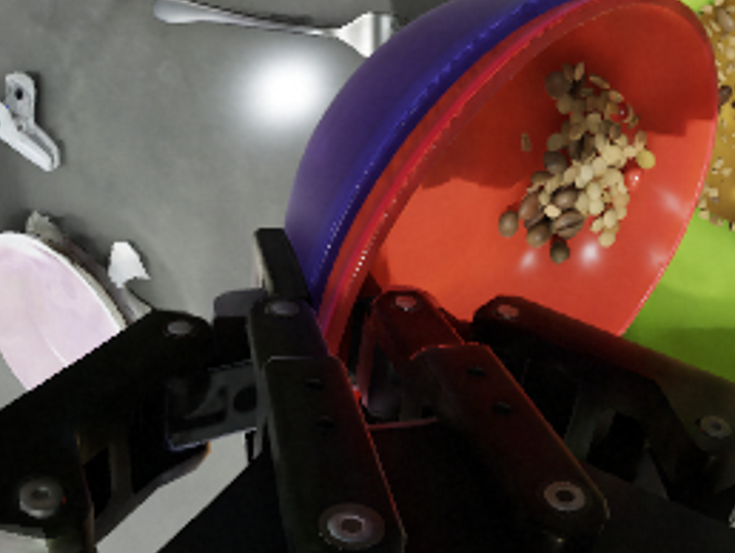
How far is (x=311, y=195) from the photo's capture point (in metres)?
0.151

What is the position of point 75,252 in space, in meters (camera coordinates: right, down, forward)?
(-0.239, -0.017, 0.566)

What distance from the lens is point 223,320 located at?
0.131 meters

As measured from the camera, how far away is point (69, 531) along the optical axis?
74 mm

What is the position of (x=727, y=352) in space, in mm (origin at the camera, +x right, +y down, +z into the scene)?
(159, 37, 296)

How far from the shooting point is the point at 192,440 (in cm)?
12.1

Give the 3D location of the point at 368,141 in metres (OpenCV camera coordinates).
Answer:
(0.001, -0.025, 0.136)

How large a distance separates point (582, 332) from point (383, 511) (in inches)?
2.49

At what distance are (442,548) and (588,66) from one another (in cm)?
16.1

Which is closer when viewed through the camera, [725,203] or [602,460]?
[602,460]

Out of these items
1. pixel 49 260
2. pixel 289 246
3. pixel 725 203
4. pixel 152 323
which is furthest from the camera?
pixel 49 260

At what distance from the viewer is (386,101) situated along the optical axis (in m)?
0.138

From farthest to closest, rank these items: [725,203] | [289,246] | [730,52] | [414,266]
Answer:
1. [725,203]
2. [730,52]
3. [414,266]
4. [289,246]

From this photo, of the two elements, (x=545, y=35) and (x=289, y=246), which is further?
(x=289, y=246)

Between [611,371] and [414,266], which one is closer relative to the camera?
[611,371]

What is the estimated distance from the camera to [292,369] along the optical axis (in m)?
0.102

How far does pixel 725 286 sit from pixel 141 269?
1.316 feet

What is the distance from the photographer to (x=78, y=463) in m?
0.083

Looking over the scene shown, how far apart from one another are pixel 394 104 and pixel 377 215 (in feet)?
0.072

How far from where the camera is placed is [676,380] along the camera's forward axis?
0.375 feet

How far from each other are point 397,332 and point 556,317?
3.1 centimetres

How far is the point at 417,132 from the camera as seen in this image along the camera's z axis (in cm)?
13.2
